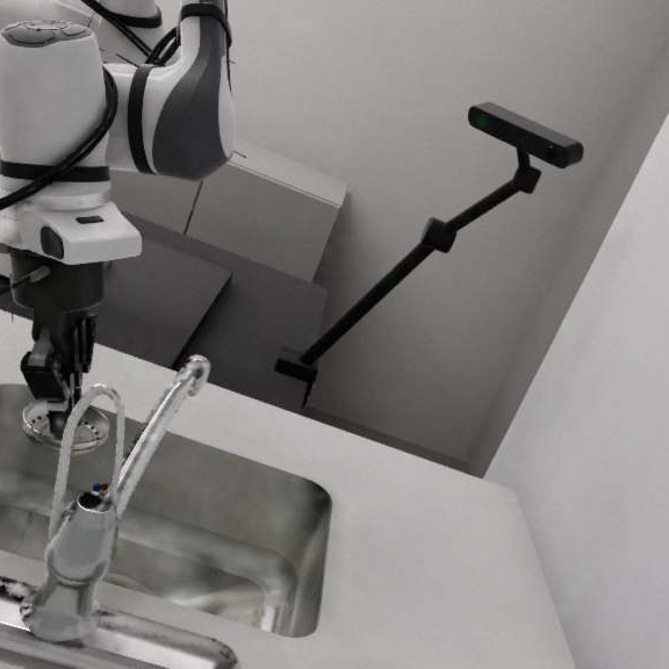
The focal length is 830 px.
[request] In terms of depth, which comes first from the camera: the tap at pixel (92, 519) or the tap spout?
[reply] tap
[request] The tap at pixel (92, 519) width, in centimeters? Just the number.
[reply] 4.0
[request] Give the true size of the tap at pixel (92, 519) along its longest axis. (in centimeters) Just the number.
[reply] 13.2
[request] Straight-line distance, the tap spout at pixel (199, 372) to the tap at pixel (92, 519), in centimeters? Just the number.
[reply] 21.2
